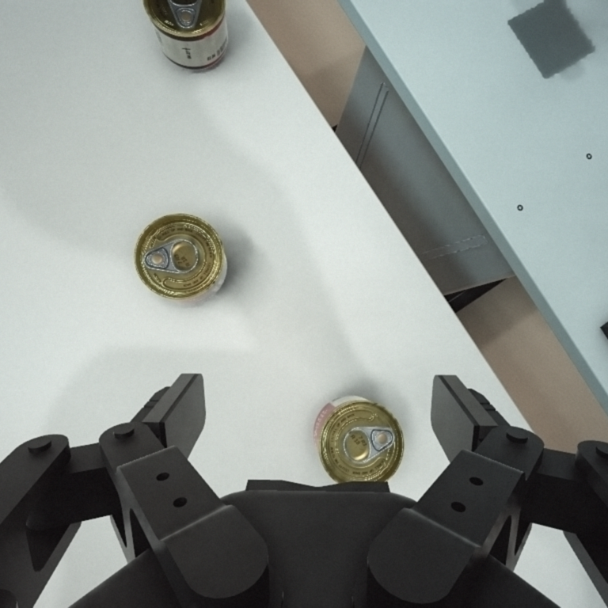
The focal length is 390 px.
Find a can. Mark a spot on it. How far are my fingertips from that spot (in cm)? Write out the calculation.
Where the fingertips would meet: at (317, 390), depth ≈ 15.2 cm
Can: at (189, 245), depth ≈ 24.1 cm
Ahead = object depth - fingertip depth = 24.1 - 15.2 = 8.9 cm
Right of the fingertips ≈ -7.6 cm
Down from the fingertips ≈ -7.0 cm
Distance = √(ahead² + right² + down²) = √(8.9² + (-7.6)² + (-7.0)²) = 13.6 cm
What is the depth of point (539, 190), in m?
0.32
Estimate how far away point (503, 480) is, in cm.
7.6
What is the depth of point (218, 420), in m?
0.27
